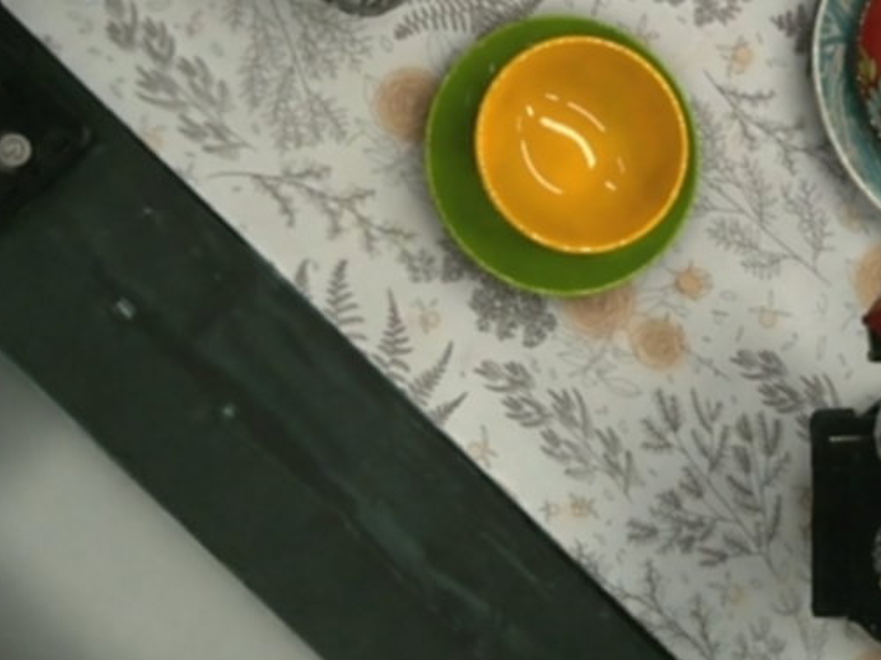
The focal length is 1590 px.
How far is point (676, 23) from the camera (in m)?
0.906
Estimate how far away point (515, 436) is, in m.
0.848
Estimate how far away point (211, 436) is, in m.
0.818
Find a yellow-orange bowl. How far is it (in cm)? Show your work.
Location: (563, 175)
Edge pixels: (504, 68), (658, 222)
Size in the image = √((658 - 504)² + (222 - 68)²) = 218 px
Real size ≈ 11.1 cm
Depth = focal length · real size / size in the image = 1590 · 11.1 / 218 = 81.0 cm
